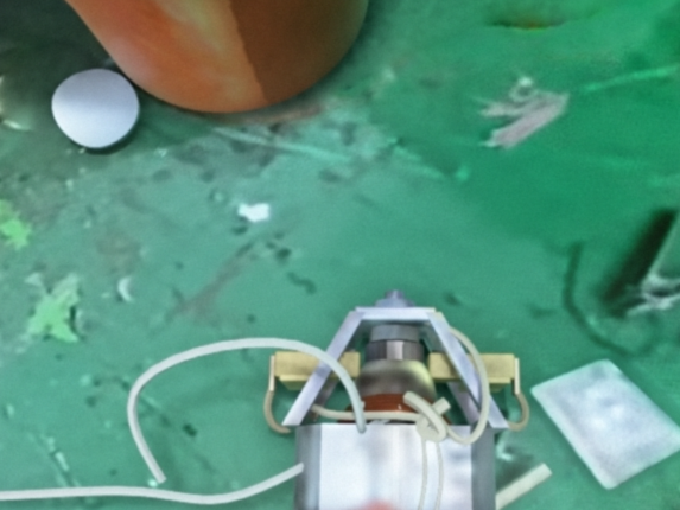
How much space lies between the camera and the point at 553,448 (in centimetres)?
29.5

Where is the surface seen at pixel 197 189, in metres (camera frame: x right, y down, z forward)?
(-0.064, -0.029, 0.338)

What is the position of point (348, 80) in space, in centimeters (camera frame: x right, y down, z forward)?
(0.4, -8.2, 35.2)

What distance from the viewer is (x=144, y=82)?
0.33m

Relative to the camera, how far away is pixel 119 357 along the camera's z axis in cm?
31.5

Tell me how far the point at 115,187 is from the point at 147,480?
0.13 m

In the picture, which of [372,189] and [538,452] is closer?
[538,452]

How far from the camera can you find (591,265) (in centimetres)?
31.8

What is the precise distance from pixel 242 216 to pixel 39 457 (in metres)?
0.13

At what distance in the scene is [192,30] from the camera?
27.6 centimetres

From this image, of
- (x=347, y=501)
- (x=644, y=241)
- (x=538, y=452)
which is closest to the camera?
(x=347, y=501)

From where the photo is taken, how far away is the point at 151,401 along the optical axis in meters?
0.31

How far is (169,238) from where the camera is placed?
0.33 m

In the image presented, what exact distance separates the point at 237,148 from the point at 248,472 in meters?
0.15

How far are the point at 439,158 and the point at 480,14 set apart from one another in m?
0.08

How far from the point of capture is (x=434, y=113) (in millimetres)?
344

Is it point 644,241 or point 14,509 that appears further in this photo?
point 644,241
